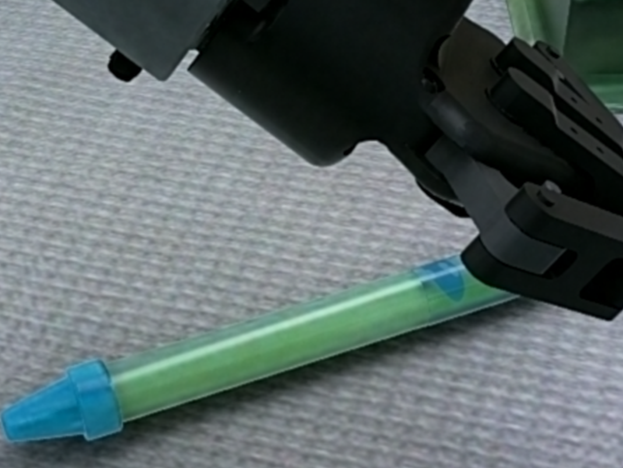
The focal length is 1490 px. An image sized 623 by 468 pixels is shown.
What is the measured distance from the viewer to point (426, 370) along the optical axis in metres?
0.61

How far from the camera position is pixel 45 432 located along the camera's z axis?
57.2 cm

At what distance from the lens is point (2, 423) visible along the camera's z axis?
1.879 ft

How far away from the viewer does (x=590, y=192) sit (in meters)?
0.39

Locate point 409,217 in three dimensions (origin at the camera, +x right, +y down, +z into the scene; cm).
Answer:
(4.5, -0.8, 68.3)

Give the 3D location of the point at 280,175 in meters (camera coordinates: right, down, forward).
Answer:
(-0.015, -0.028, 0.708)

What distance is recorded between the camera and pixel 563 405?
23.45 inches

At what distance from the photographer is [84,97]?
0.76 meters

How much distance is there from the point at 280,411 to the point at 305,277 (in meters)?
0.08

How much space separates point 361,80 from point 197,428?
260 mm

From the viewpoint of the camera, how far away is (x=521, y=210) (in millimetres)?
349

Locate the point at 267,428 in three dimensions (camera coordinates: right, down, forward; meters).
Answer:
(-0.018, 0.078, 0.591)

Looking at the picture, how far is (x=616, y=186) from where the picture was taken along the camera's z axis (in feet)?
1.28

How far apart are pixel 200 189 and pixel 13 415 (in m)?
0.17

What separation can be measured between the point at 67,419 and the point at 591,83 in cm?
32.9

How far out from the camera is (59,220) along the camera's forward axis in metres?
0.69
